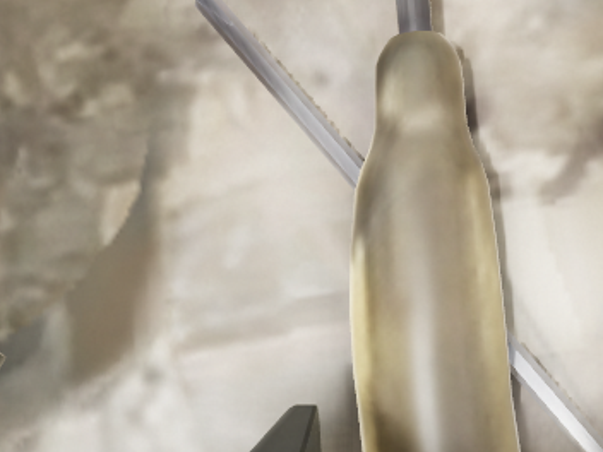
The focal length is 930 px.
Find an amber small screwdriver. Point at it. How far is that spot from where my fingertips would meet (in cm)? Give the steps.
Where the fingertips would meet: at (464, 441), depth ≈ 10.6 cm
Amber small screwdriver: at (437, 298), depth ≈ 10.7 cm
Ahead = object depth - fingertip depth = 10.7 - 10.6 = 0.1 cm
Right of the fingertips ≈ -0.3 cm
Down from the fingertips ≈ -1.6 cm
Total distance = √(ahead² + right² + down²) = √(0.1² + (-0.3)² + (-1.6)²) = 1.6 cm
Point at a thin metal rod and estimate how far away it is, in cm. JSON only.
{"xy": [228, 21], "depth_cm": 12.5}
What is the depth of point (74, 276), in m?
0.134
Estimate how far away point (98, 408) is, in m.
0.134
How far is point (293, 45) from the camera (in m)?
0.128
